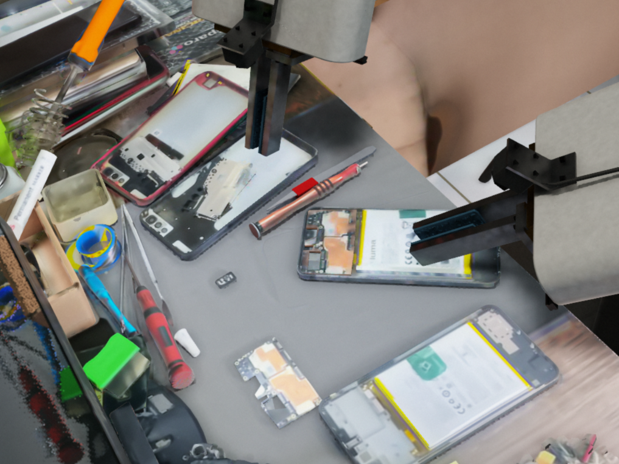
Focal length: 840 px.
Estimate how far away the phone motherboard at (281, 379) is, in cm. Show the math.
Physical size ≈ 3.7 cm
Edges: (256, 396), (298, 368)
Apparent size = sqrt((298 - 256)^2 + (396 - 368)^2) = 50 px
Distance from the camera = focal length * physical size / apparent size = 840 * 3.7 / 50 = 62.2 cm
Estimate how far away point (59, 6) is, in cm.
90.6
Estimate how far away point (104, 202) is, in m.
0.753
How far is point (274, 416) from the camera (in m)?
0.591
